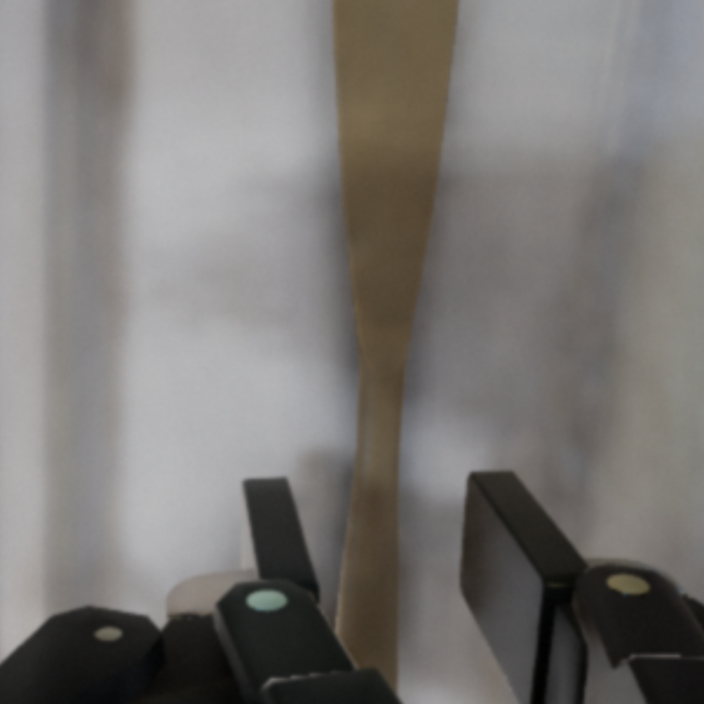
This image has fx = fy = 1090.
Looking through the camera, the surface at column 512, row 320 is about 0.199 metres away.
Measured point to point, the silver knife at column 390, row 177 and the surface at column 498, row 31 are 0.029 metres apart.
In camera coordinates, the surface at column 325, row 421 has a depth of 0.198 metres.
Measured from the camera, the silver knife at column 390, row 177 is 0.185 metres away.
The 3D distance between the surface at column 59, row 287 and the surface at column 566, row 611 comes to 0.098 metres.
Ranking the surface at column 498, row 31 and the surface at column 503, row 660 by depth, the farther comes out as the surface at column 498, row 31.
